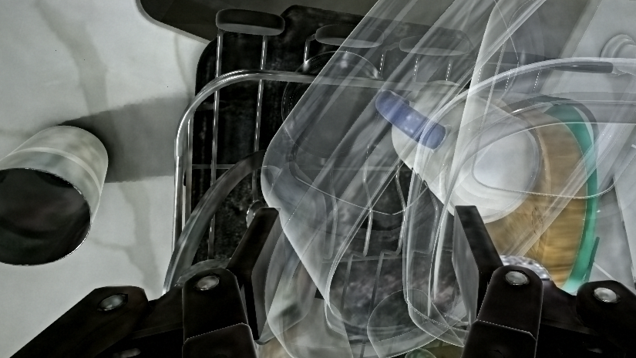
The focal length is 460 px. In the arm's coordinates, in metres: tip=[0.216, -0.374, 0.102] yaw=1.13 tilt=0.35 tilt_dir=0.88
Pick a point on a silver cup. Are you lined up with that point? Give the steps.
Silver cup: at (64, 171)
Where the gripper would land: (342, 180)
Offset right in the image ≈ -0.145 m
Offset up in the image ≈ -0.041 m
Image right, in the arm's axes = (cos(yaw), sin(yaw)) = (cos(1.13), sin(1.13)) = (0.427, 0.904)
Image up, in the arm's axes = (-sin(yaw), cos(yaw)) = (-0.904, 0.427)
Move = offset right × image right + offset up × image up = -0.145 × (0.427, 0.904) + (-0.041) × (-0.904, 0.427) = (-0.025, -0.149) m
Goal = tip + move = (0.216, -0.374) + (-0.025, -0.149) = (0.191, -0.523) m
Distance to move = √((-0.025)² + (-0.149)²) = 0.151 m
Lined up (within 0.02 m)? 0.151 ≥ 0.02, so no
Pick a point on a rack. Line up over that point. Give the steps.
Rack: at (254, 19)
Where the gripper would land: (342, 180)
Offset right in the image ≈ -0.023 m
Offset up in the image ≈ 0.053 m
Image right, in the arm's axes = (cos(yaw), sin(yaw)) = (cos(1.13), sin(1.13)) = (0.427, 0.904)
Image up, in the arm's axes = (-sin(yaw), cos(yaw)) = (-0.904, 0.427)
Move = offset right × image right + offset up × image up = -0.023 × (0.427, 0.904) + 0.053 × (-0.904, 0.427) = (-0.058, 0.002) m
Goal = tip + move = (0.216, -0.374) + (-0.058, 0.002) = (0.158, -0.372) m
Distance to move = √((-0.058)² + 0.002²) = 0.058 m
Lined up before moving (within 0.02 m)? 0.058 ≥ 0.02, so no
